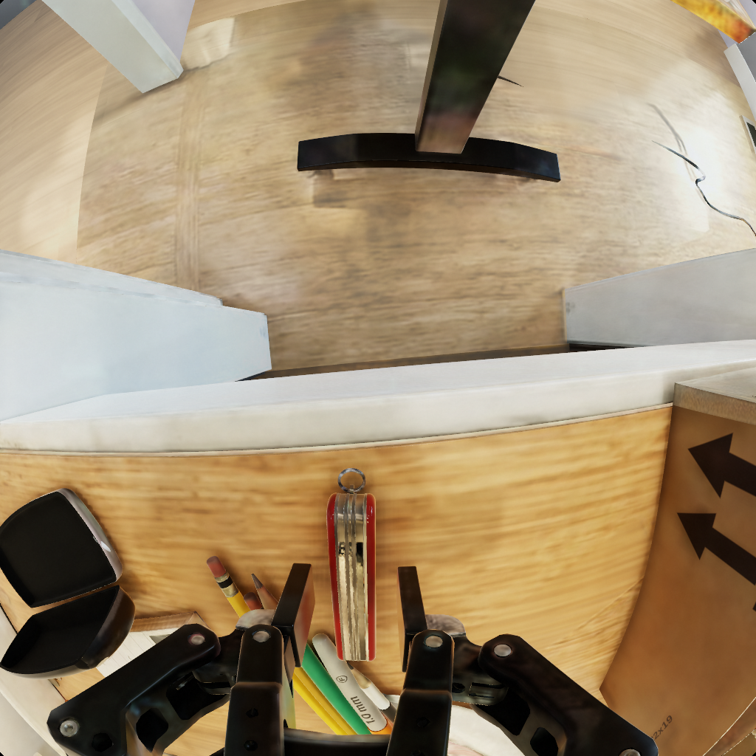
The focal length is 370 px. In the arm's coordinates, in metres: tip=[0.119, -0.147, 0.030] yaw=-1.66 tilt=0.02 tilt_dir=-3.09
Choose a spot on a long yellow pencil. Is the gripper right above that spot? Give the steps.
Long yellow pencil: pixel (239, 609)
Going straight down, the gripper lands at: (357, 559)
Offset right in the picture ≈ -0.057 m
Offset up in the picture ≈ -0.030 m
Picture right, in the arm's axes = (cos(yaw), sin(yaw)) = (cos(-1.66), sin(-1.66)) = (-0.089, -0.996)
Picture up, in the arm's axes = (-sin(yaw), cos(yaw)) = (0.996, -0.089)
Move = offset right · picture right + offset up · picture up = -0.057 · (-0.089, -0.996) + (-0.030) · (0.996, -0.089) = (-0.025, 0.059) m
New position = tip + move = (0.119, -0.147) + (-0.025, 0.059) = (0.094, -0.088) m
Distance to move = √((-0.025)² + 0.059²) = 0.064 m
Lined up (within 0.02 m)? 0.064 ≥ 0.02, so no
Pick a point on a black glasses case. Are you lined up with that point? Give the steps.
Black glasses case: pixel (49, 549)
Going straight down, the gripper lands at: (357, 559)
Offset right in the picture ≈ -0.199 m
Offset up in the picture ≈ -0.030 m (measured parallel to the ground, though from here the point appears above the landing spot)
Picture right, in the arm's axes = (cos(yaw), sin(yaw)) = (cos(-1.66), sin(-1.66)) = (-0.089, -0.996)
Picture up, in the arm's axes = (-sin(yaw), cos(yaw)) = (0.996, -0.089)
Move = offset right · picture right + offset up · picture up = -0.199 · (-0.089, -0.996) + (-0.030) · (0.996, -0.089) = (-0.012, 0.201) m
New position = tip + move = (0.119, -0.147) + (-0.012, 0.201) = (0.107, 0.054) m
Distance to move = √((-0.012)² + 0.201²) = 0.201 m
Lined up (within 0.02 m)? 0.201 ≥ 0.02, so no
